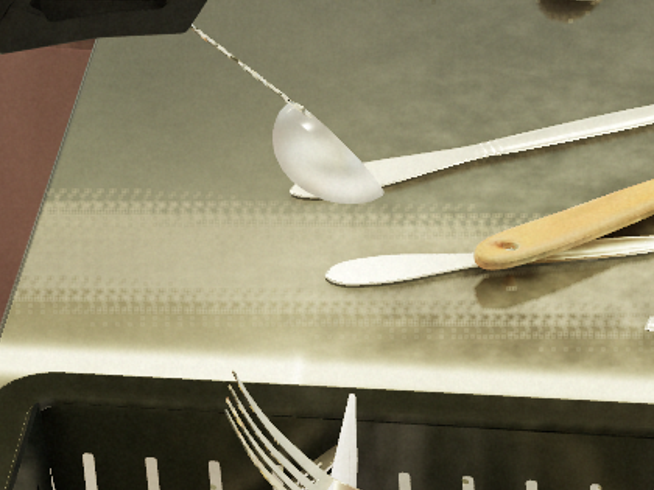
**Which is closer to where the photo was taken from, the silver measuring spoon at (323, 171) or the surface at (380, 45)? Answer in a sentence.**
Measured from the camera, the closer of the silver measuring spoon at (323, 171) and the surface at (380, 45) is the silver measuring spoon at (323, 171).

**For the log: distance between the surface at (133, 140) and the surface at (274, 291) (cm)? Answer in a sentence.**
From the surface at (133, 140) to the surface at (274, 291) it is 13 cm.

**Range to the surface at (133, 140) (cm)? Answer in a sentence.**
The camera is separated from the surface at (133, 140) by 213 cm.

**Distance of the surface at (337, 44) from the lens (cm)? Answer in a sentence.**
The range from the camera to the surface at (337, 44) is 219 cm.

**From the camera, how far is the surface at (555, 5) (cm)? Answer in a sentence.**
The distance from the camera to the surface at (555, 5) is 221 cm.

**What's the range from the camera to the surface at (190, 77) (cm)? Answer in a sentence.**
The estimated depth of the surface at (190, 77) from the camera is 217 cm.

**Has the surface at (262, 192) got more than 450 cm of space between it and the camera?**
no

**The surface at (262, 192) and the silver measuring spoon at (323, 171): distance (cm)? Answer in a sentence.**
From the surface at (262, 192) to the silver measuring spoon at (323, 171) it is 54 cm.

